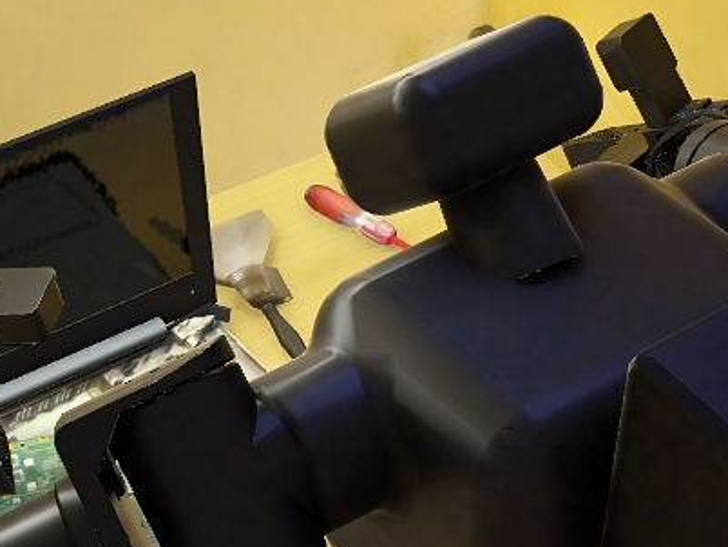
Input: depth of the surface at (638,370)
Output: Roughly 1.66 m.
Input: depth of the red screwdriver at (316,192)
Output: Roughly 2.61 m.
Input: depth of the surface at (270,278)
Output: Roughly 2.54 m.
